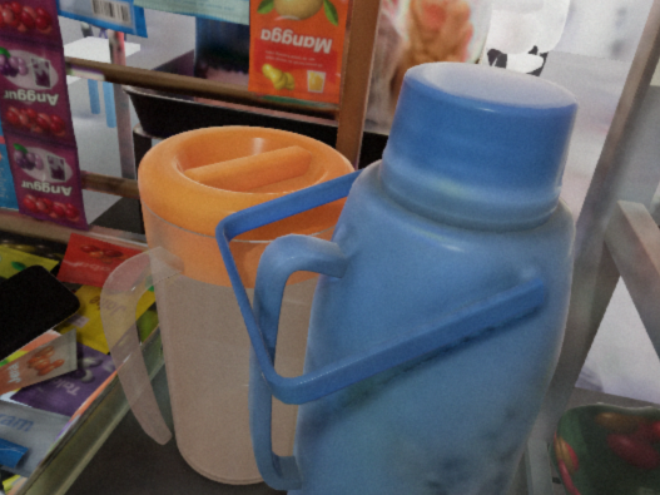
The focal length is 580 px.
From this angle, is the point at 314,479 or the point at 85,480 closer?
the point at 314,479

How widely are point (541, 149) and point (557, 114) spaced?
1.4 cm

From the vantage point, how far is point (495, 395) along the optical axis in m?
0.25

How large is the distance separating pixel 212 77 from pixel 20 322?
0.33 metres

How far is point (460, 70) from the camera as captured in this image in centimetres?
25.4

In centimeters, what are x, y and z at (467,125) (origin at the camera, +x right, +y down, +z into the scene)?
(5.2, -4.5, 21.8)

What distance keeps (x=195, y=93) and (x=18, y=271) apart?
0.24 meters

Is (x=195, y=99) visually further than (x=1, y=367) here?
Yes

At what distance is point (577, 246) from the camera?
0.33 metres

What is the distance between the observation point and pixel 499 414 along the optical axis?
256 millimetres

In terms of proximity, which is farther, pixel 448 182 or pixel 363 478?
pixel 363 478

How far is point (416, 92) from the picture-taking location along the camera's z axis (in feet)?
0.75

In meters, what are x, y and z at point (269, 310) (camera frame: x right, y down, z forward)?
(-0.026, 0.028, 0.258)

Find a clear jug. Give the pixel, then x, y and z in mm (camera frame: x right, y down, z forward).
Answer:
[199, 366], at (-90, 83, 404)

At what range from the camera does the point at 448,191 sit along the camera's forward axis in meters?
0.23

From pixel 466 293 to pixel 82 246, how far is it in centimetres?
45.4

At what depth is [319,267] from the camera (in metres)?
0.25

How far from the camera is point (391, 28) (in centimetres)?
65.4
